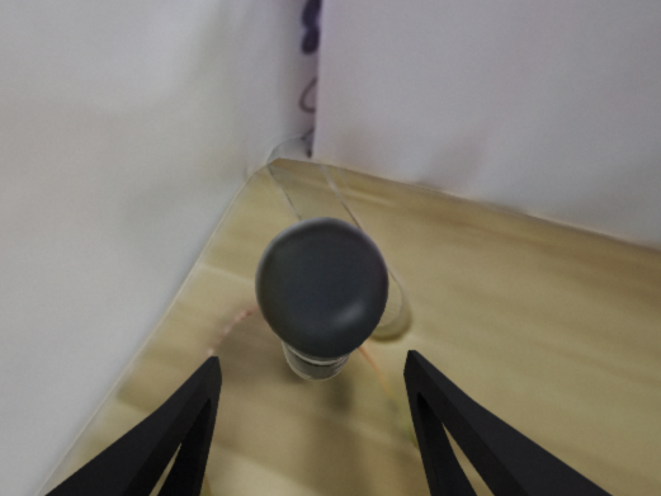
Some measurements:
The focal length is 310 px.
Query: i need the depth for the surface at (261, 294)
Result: 9.1 cm
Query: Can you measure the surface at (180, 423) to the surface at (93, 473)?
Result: 2.3 cm
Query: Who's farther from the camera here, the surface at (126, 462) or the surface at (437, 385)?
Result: The surface at (437, 385)
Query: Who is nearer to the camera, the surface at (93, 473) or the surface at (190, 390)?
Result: The surface at (93, 473)
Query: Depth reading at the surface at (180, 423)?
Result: 8.6 cm
